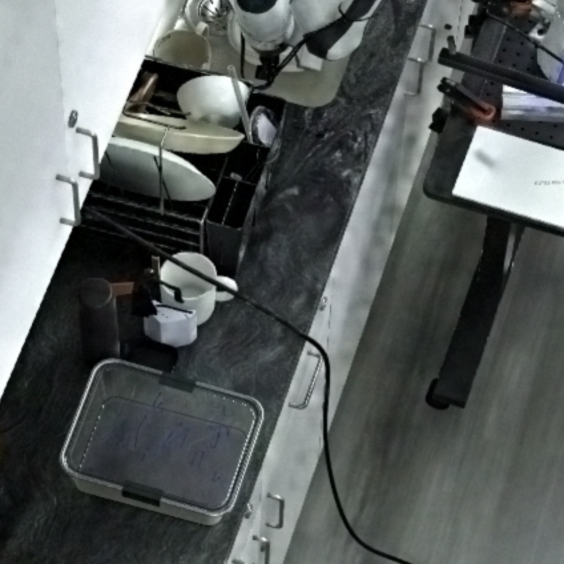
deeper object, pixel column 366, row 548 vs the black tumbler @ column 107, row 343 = pixel column 366, row 548
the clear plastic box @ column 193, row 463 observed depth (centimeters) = 379
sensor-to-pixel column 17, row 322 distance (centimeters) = 339
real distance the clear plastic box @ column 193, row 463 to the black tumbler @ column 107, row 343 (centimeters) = 25
